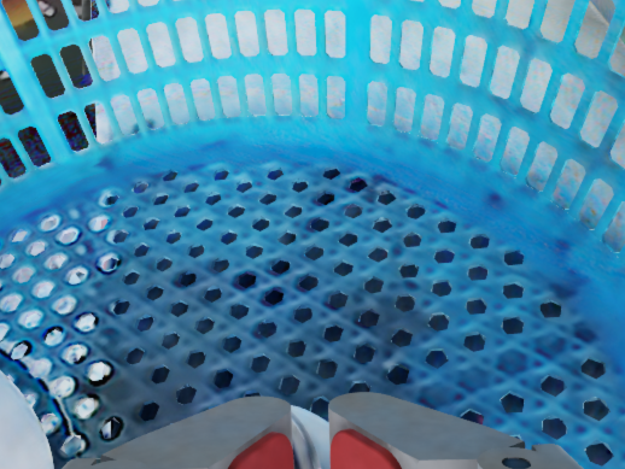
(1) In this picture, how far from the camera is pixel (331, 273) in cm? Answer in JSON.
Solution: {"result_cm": 32.3}
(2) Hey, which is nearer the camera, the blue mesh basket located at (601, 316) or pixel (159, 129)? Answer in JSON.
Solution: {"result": "blue mesh basket located at (601, 316)"}
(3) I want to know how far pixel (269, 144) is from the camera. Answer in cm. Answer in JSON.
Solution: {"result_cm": 38.1}
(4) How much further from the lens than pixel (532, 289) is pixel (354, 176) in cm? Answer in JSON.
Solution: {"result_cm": 5.3}
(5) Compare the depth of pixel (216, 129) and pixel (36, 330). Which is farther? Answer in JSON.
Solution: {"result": "pixel (216, 129)"}
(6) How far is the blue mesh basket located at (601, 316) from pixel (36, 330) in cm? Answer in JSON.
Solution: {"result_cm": 23.7}
